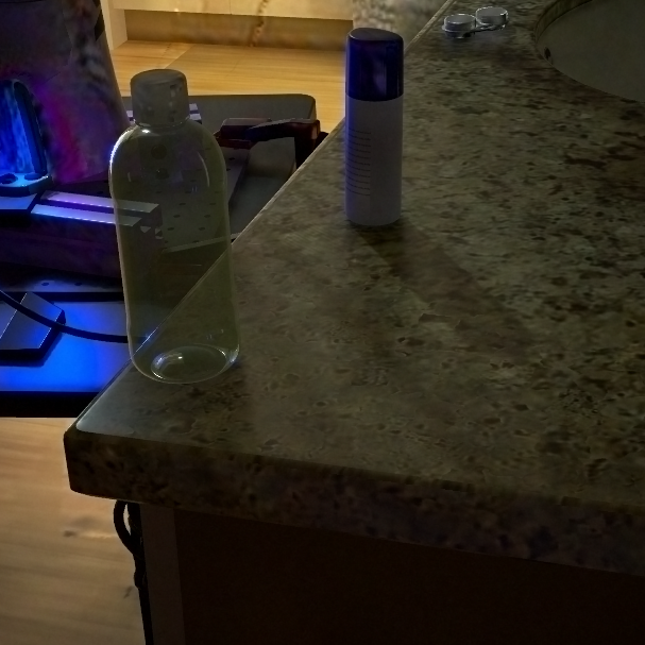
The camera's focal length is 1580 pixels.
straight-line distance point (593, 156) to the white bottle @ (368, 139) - 0.195 m
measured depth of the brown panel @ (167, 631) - 0.852 m
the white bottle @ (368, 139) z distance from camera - 0.967 m
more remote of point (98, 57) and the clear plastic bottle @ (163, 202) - point (98, 57)
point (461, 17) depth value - 1.348 m
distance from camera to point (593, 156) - 1.081 m
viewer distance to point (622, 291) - 0.897 m
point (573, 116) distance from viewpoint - 1.153 m
